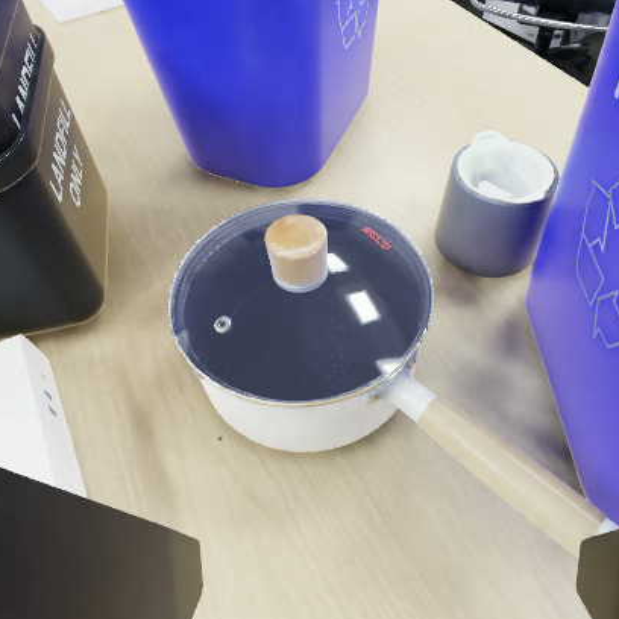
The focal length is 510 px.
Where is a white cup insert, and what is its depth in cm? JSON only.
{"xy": [519, 181], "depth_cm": 43.4}
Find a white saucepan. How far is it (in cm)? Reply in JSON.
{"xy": [269, 428], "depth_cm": 31.6}
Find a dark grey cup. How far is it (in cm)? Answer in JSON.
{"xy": [460, 237], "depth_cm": 42.6}
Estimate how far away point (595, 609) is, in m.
0.092
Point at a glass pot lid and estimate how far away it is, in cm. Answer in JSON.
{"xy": [348, 322], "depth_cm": 29.8}
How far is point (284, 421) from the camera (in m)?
0.303
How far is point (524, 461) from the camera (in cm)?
25.8
